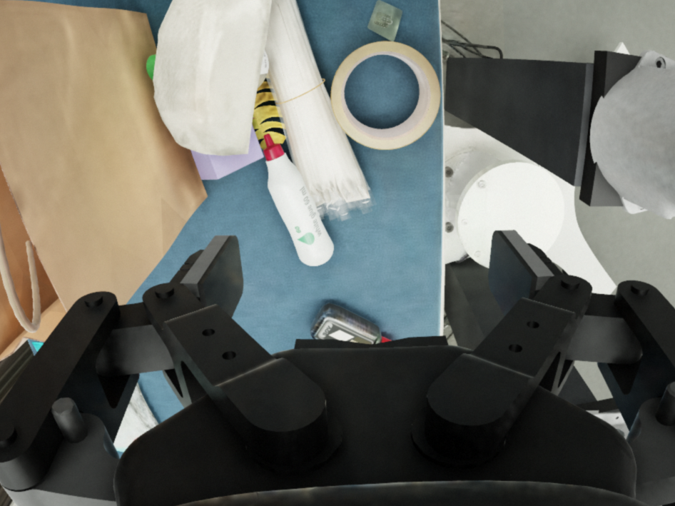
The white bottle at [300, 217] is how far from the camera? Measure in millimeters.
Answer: 430 millimeters
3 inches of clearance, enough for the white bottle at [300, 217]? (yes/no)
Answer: yes
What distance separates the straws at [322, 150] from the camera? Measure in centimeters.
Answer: 41.2 centimeters
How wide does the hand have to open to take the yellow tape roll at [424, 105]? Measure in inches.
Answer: 3.8 inches
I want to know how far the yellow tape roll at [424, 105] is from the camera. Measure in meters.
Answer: 0.402 meters
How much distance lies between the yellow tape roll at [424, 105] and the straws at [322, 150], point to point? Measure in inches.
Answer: 4.0 inches
